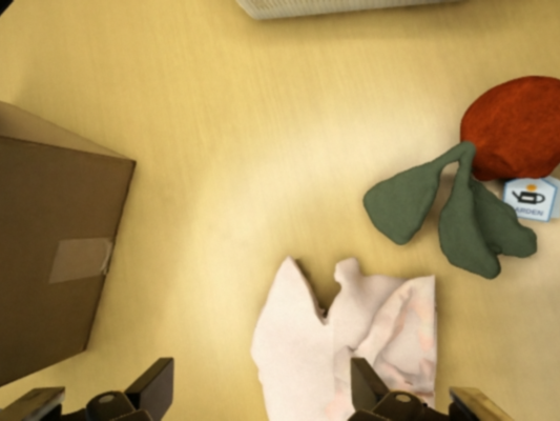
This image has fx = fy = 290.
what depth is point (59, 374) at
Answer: 56.2 cm.
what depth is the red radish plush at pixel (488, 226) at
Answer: 25.5 cm.
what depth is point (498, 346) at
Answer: 26.5 cm.
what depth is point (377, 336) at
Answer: 26.4 cm.
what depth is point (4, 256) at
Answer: 35.9 cm.
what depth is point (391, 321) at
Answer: 26.6 cm.
